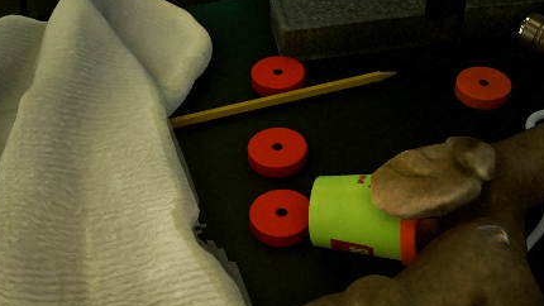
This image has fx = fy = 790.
From where the picture was taken, the red disc near [282, 71] is about 0.529 m away.
In this image, the spot at [430, 32] is behind the brown knobbly toy near [462, 257] by roughly 0.201 m.
In terms of distance to the camera, between the spot at [284, 108] and the lime-green tapered container near [348, 197] the larger belongs to the spot at [284, 108].
The red disc near [282, 71] and the lime-green tapered container near [348, 197] sit about 0.152 m from each other.
The estimated depth of the spot at [72, 215] from the camera is 0.410 m.
The camera is separated from the spot at [109, 278] by 0.390 m.
Seen from the camera, the spot at [234, 91] lies at a depth of 0.529 m.
